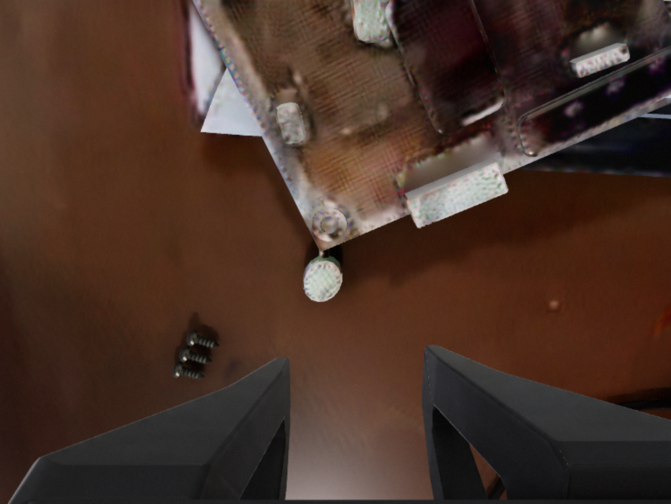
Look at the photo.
> What distance separates the point at (669, 118) from the point at (208, 6)? Answer in centimetres. No need to be exact. Tell me briefly.
About 11 centimeters apart.
> What distance separates the point at (292, 138) from the point at (385, 125)? Answer in centimetres. No need to be exact. Tell me briefly.
About 2 centimeters apart.
> What distance separates the point at (429, 187) from the point at (414, 152)? Answer in centimetres. No need to be exact. Tell me briefly.
About 1 centimeter apart.
> Range to the point at (429, 187)? Answer in centimetres. No need to be exact. Tell me briefly.
16 centimeters or so.
> Tell me the distance from the viewpoint to the point at (385, 125). Answer in centimetres. No need to be exact. Tell me briefly.
Somewhere near 16 centimeters.
> Tell me how far into the scene the point at (414, 152) sits, measured from the camera. Answer in centimetres. No need to be exact. Tell me briefly.
16 centimeters or so.
> What depth does the camera see the point at (292, 138) at? Answer in centimetres. No need to be exact. Tell me briefly.
Somewhere near 16 centimeters.
